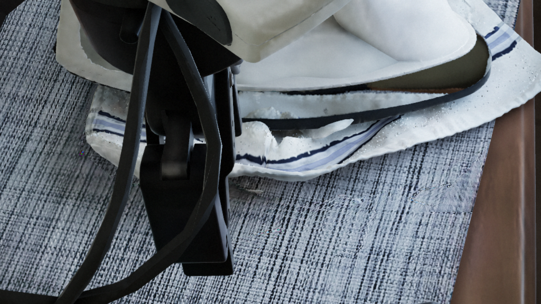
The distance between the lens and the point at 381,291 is 0.80 metres.
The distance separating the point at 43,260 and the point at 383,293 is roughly 0.19 metres.
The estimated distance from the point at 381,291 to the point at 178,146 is 0.27 metres.
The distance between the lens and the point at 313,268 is 0.81 metres.
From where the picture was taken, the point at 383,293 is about 0.79 metres away.
